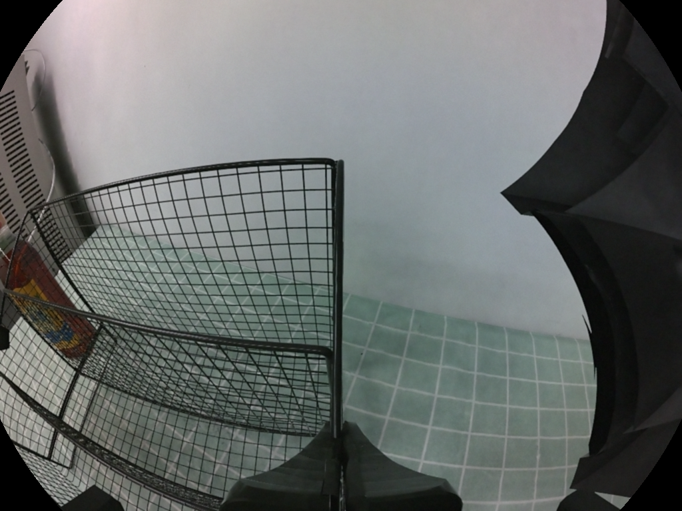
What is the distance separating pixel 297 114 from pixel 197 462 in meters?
0.380

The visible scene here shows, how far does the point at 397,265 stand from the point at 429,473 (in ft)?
0.796

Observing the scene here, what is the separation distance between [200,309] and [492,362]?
0.415m

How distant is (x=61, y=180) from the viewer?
59.8 centimetres

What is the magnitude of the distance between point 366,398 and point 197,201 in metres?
0.371

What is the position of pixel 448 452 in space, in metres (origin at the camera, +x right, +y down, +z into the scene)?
(0.110, 0.201, 0.197)

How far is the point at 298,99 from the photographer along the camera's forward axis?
0.226 m

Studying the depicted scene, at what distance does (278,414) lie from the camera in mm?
237

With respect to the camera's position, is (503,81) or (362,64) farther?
(362,64)

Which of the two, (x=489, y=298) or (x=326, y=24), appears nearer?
(x=326, y=24)

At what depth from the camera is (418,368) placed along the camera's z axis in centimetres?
27.9

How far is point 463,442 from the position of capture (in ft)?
0.665

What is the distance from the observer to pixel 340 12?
15.9 cm

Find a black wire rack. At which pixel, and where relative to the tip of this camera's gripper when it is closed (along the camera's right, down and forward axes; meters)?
[336, 424], offset (-0.002, -0.021, -0.017)

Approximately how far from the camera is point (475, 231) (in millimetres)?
252

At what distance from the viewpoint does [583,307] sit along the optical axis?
246mm

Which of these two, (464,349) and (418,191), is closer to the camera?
(418,191)

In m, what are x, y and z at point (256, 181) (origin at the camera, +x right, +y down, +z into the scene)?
(-0.107, -0.093, 0.308)
